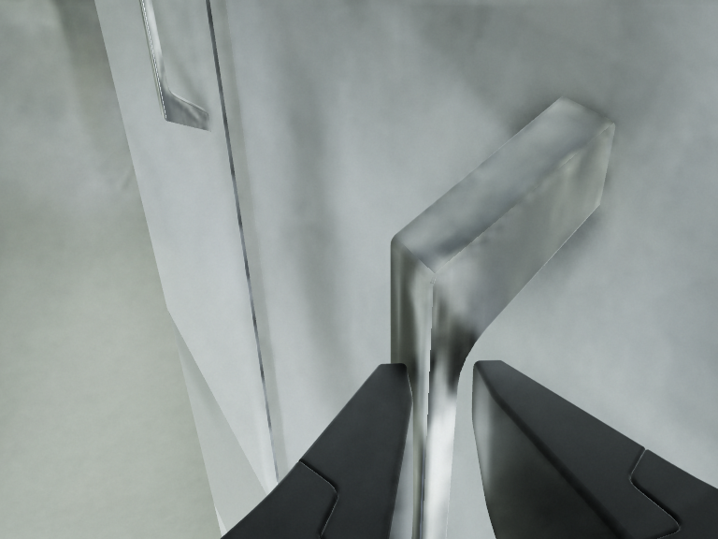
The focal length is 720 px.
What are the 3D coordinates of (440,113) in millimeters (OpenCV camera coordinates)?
(15, -28, 132)

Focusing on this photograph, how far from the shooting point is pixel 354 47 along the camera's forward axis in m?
0.154

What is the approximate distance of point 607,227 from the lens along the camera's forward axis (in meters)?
0.102

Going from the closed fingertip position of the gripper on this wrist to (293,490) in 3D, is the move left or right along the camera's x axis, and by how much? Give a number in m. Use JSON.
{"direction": "left", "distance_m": 0.017}

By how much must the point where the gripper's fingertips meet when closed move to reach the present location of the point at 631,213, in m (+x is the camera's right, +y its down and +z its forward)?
(0.026, -0.027, -0.013)

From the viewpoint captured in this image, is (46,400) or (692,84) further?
(46,400)

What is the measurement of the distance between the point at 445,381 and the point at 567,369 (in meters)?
0.027

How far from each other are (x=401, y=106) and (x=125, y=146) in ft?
2.883

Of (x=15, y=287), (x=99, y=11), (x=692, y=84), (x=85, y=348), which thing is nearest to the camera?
(x=692, y=84)

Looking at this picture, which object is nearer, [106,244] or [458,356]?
[458,356]

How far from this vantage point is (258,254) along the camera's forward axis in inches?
19.08

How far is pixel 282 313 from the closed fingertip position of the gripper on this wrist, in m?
0.166

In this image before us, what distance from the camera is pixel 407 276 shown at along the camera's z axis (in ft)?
0.324

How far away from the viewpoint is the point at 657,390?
0.103 m

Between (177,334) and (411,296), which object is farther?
(177,334)

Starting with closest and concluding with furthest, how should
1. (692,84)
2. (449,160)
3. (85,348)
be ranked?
1. (692,84)
2. (449,160)
3. (85,348)

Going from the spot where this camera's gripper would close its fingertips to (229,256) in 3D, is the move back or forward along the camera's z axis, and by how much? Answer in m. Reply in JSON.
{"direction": "forward", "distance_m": 0.449}

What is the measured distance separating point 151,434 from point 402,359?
1211mm

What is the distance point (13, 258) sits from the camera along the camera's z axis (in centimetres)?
96.1

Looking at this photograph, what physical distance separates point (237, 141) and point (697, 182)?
38.5 cm

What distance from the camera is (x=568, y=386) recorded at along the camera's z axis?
12.2 centimetres

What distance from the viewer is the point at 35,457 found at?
114.4cm

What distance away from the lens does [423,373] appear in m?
0.104

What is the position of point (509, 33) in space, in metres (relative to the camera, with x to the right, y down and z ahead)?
(0.023, -0.035, 0.108)

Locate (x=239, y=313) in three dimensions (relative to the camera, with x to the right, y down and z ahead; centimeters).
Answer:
(-9.6, 3.6, 58.9)

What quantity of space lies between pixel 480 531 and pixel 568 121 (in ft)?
0.367

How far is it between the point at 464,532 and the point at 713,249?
11.9 cm
